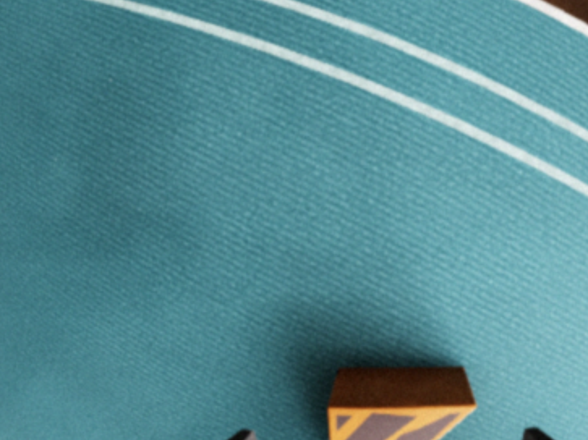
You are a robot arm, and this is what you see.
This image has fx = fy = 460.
Say how far the surface at (490, 167) is from the orange striped triangle block at (400, 410).
1) 7.5 cm 2) 21.2 cm 3) 12.7 cm
1) 7.5 cm
From the camera, how far is the surface at (465, 99)?
1) 23.6 cm 2) 12.8 cm
2) 12.8 cm
I need to know: is the orange striped triangle block at (400, 410) over 9 cm from the camera?
1) Yes 2) No
1) Yes
What distance separates the surface at (305, 235) from the camera?
1) 14.3 cm 2) 25.6 cm
1) 14.3 cm
Checking: how far is the surface at (490, 167) from my camera right now?
1) 18.1 cm 2) 12.9 cm
2) 12.9 cm
The surface at (266, 60) to the surface at (23, 285), how far?
1) 13.1 cm 2) 27.0 cm 3) 6.4 cm 4) 3.1 cm
1) 13.1 cm
What's the distance to the surface at (266, 60) from the camera position?
1) 7.5 cm 2) 14.0 cm
2) 14.0 cm
